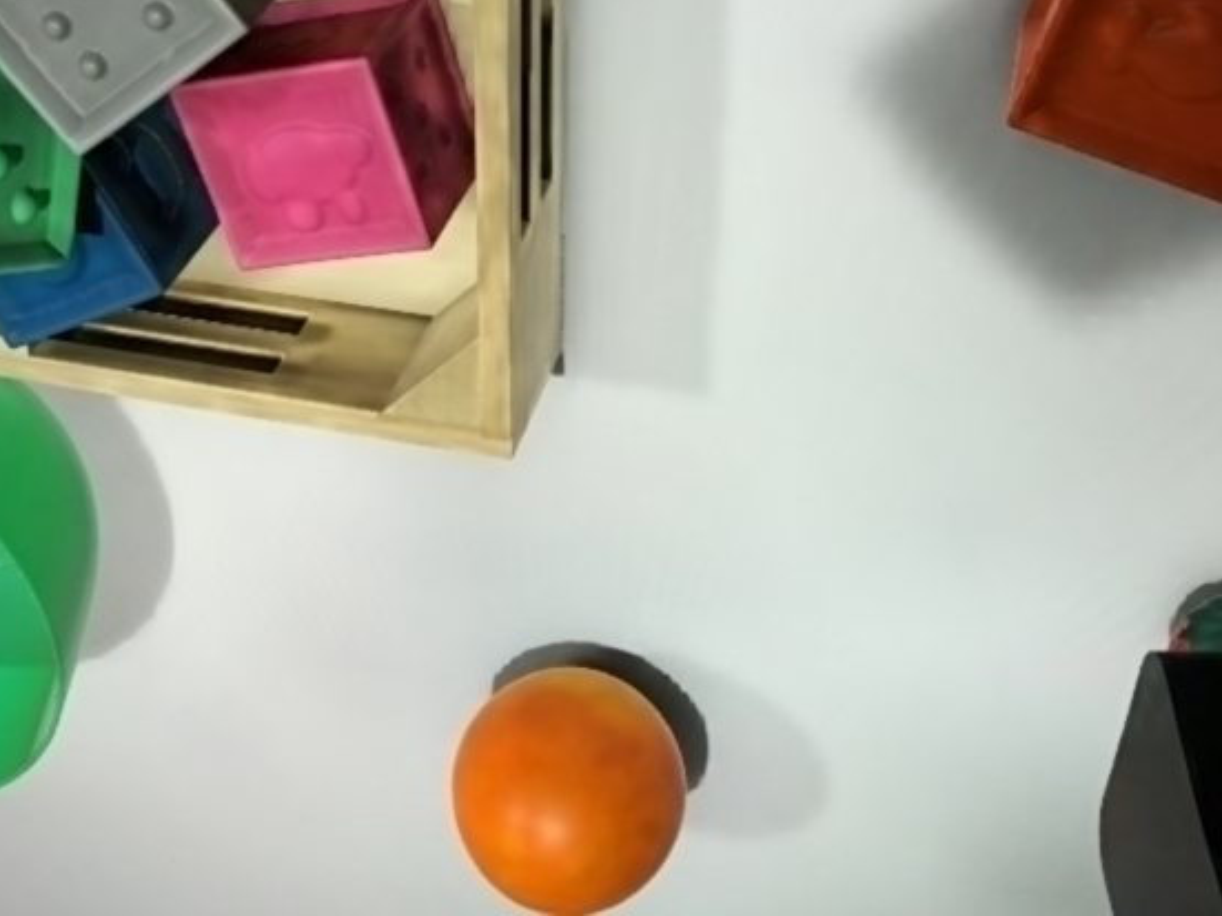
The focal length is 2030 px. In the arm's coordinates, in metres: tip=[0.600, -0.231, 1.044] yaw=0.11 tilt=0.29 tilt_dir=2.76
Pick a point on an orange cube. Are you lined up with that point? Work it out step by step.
Orange cube: pixel (1198, 92)
Spot straight below the gripper: above the image
Gap right in the image: about 0.069 m
Gap up in the image: about -0.102 m
Image right, in the arm's axes = (cos(yaw), sin(yaw)) = (cos(0.11), sin(0.11)) = (0.994, 0.110)
Image up, in the arm's axes = (-sin(yaw), cos(yaw)) = (-0.110, 0.994)
Move = gap right * image right + gap up * image up = 0.069 * (0.994, 0.110) + (-0.102) * (-0.110, 0.994) = (0.080, -0.094) m
Target = tip + move = (0.600, -0.231) + (0.080, -0.094) = (0.680, -0.325) m
Length of the move = sqrt(0.080^2 + (-0.094)^2) = 0.123 m
Lined up (within 0.02 m)? 0.123 >= 0.02, so no
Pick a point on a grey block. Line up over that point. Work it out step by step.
Grey block: pixel (100, 16)
Spot straight below the gripper: above the image
Gap right in the image: about -0.166 m
Gap up in the image: about -0.098 m
Image right, in the arm's axes = (cos(yaw), sin(yaw)) = (cos(0.11), sin(0.11)) = (0.994, 0.110)
Image up, in the arm's axes = (-sin(yaw), cos(yaw)) = (-0.110, 0.994)
Move = gap right * image right + gap up * image up = -0.166 * (0.994, 0.110) + (-0.098) * (-0.110, 0.994) = (-0.154, -0.116) m
Target = tip + move = (0.600, -0.231) + (-0.154, -0.116) = (0.446, -0.347) m
Length of the move = sqrt((-0.154)^2 + (-0.116)^2) = 0.193 m
Lined up to begin with (within 0.02 m)? 0.193 >= 0.02, so no
